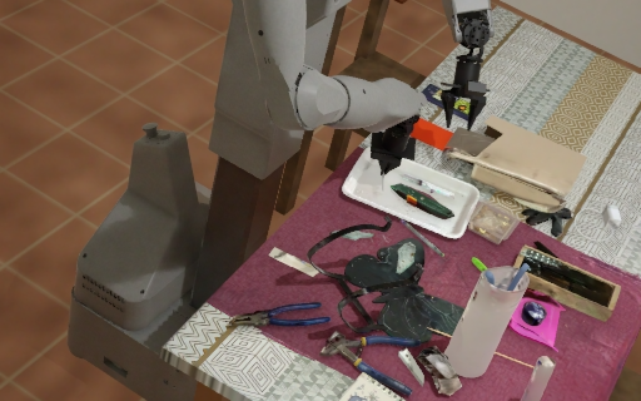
The blue handled pliers at x=334, y=346 is at a depth of 219 cm.
The wooden box at x=574, y=302 lies at roughly 243 cm from the camera.
The z-distance from the camera to the beige bag at x=538, y=178 is 268 cm.
Between point x=498, y=282 and the clear plastic container at x=493, y=238, the more distant from the lens is the clear plastic container at x=493, y=238.
The Euclidean distance from the wooden box at x=574, y=302 to the beige bag at x=538, y=178 measures 37 cm.
